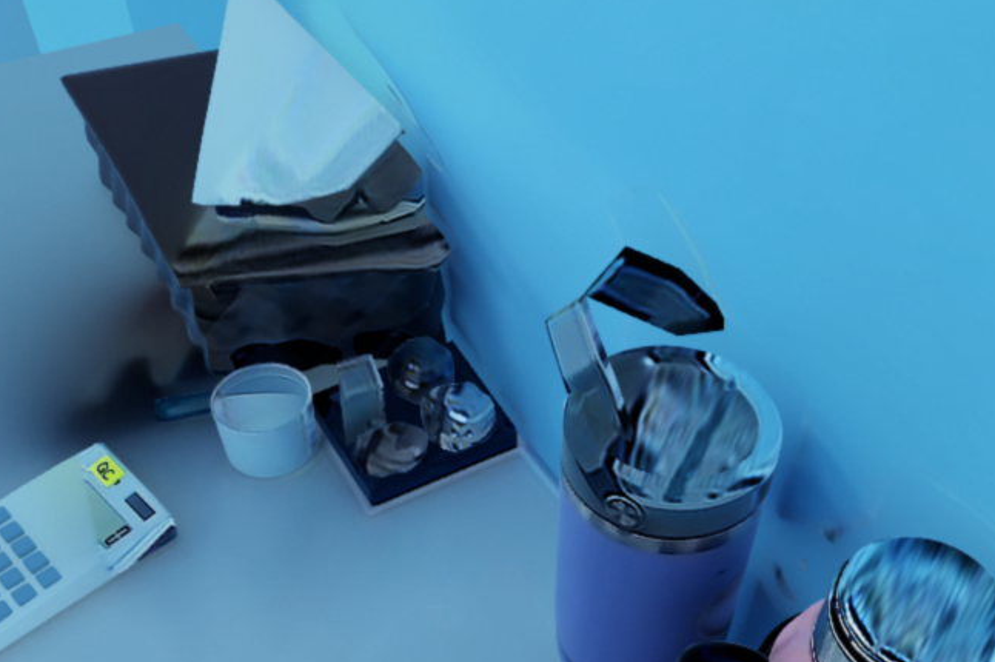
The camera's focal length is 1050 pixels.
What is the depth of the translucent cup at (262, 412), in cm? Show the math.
True size ≈ 7.9 cm
Edge pixels: (256, 365), (271, 477)
Size in the image = √((271 - 256)² + (477 - 365)²) = 113 px
Distance from the camera = focal length · true size / size in the image = 1050 · 7.9 / 113 = 73.4 cm
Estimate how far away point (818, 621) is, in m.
0.38
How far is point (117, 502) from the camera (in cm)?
66.9
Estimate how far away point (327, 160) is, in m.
0.68
